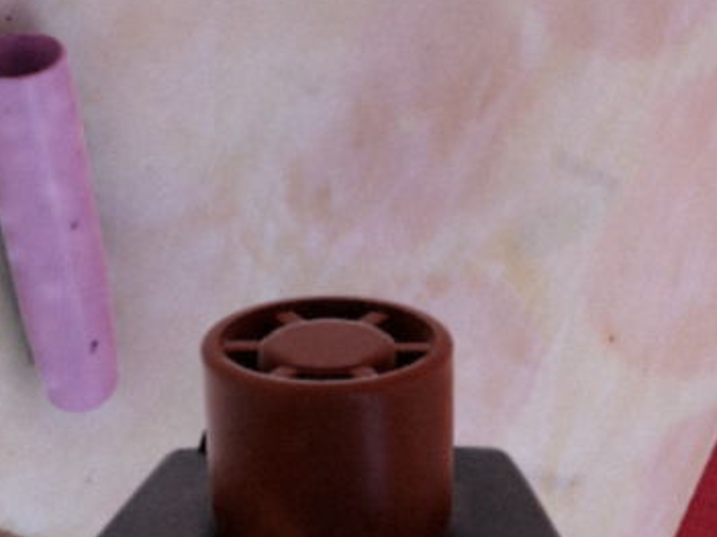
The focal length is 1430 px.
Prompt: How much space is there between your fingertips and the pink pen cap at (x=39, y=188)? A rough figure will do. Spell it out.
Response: twelve centimetres

